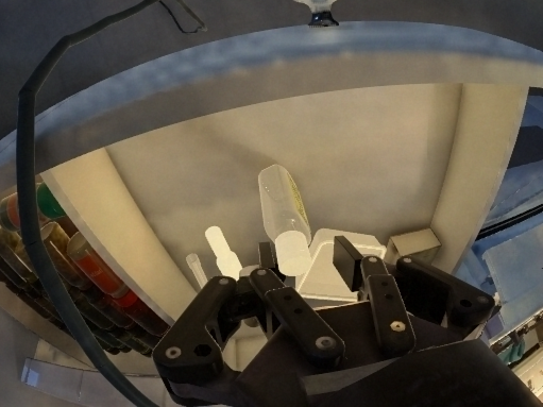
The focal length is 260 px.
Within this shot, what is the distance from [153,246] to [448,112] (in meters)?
0.338

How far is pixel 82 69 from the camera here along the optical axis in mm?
714

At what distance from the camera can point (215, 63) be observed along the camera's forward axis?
70mm

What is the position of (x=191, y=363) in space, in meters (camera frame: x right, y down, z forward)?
(-0.025, 0.050, 0.068)

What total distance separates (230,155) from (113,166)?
0.111 meters

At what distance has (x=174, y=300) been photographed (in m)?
0.279

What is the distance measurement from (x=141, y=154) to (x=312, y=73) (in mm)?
190

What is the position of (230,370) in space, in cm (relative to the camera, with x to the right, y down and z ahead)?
(-1.4, 5.6, 7.5)

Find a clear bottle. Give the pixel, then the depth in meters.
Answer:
(277,180), 0.207 meters

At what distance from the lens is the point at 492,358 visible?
3.3 centimetres

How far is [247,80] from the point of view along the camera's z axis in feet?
0.224

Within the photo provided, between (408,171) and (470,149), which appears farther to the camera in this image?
(408,171)

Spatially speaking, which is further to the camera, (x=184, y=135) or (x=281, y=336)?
(x=184, y=135)

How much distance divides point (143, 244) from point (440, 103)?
32.5 centimetres

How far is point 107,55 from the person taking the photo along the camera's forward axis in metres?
0.708

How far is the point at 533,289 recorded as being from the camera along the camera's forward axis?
209 mm

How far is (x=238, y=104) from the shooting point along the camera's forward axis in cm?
7.3

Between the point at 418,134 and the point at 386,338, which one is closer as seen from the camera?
the point at 386,338
